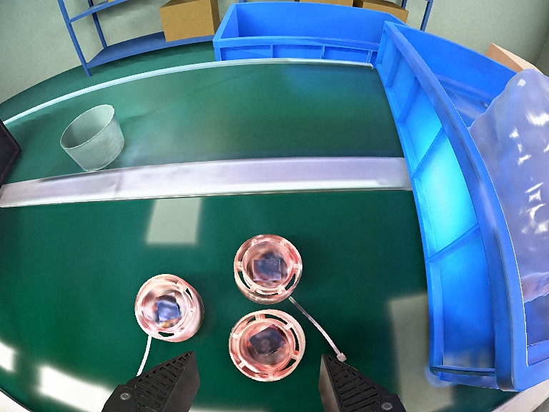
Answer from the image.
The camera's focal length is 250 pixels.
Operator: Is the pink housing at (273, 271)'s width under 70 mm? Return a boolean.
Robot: true
